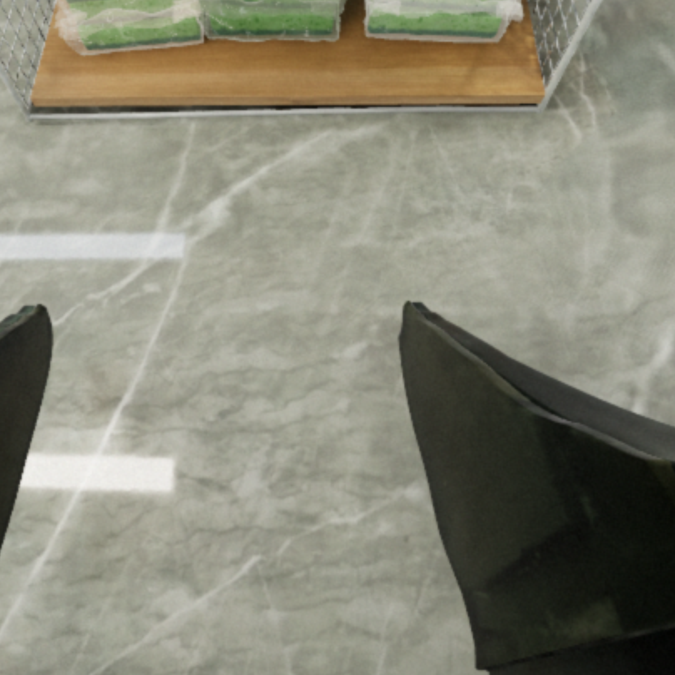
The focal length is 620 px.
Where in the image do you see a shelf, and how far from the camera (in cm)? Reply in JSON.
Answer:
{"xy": [515, 62], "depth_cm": 35.0}

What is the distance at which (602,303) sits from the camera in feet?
1.07

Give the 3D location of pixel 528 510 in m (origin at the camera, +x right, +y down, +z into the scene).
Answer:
(0.025, 0.022, 0.097)

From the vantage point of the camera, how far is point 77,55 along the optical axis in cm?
33.4

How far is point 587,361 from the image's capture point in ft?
1.04

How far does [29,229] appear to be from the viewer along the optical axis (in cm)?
31.5

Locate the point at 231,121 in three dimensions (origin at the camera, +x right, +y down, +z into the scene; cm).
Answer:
(-6.3, -12.8, 34.5)

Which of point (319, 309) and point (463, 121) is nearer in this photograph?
point (319, 309)

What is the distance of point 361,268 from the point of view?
0.32 meters

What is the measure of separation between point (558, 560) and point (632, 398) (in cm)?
24.4

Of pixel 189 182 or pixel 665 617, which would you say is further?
pixel 189 182

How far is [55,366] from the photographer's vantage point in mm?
294

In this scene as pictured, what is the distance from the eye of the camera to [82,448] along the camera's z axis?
284 millimetres

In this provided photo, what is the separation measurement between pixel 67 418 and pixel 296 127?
0.20 metres

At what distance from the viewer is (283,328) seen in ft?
1.01

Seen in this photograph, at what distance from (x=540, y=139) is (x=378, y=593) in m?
0.24

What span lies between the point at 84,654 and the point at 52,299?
158 millimetres

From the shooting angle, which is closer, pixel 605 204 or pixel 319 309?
pixel 319 309
